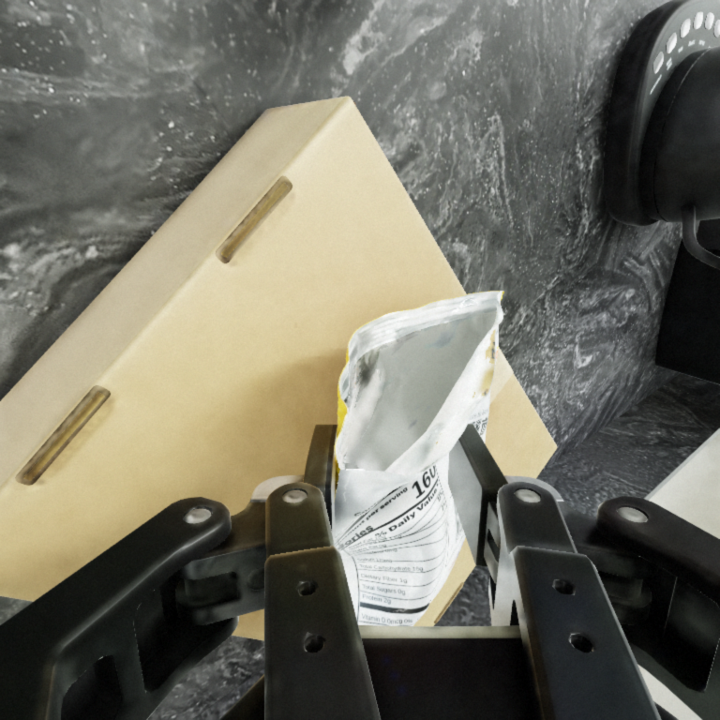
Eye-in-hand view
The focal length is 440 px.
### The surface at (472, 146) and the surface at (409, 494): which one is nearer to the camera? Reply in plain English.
The surface at (409, 494) is nearer.

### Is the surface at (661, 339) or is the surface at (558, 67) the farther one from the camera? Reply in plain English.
Farther: the surface at (661, 339)

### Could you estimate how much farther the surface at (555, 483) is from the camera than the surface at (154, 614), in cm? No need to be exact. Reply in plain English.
The gap is 45 centimetres.

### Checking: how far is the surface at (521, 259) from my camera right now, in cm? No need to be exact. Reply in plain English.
About 38 centimetres from the camera.

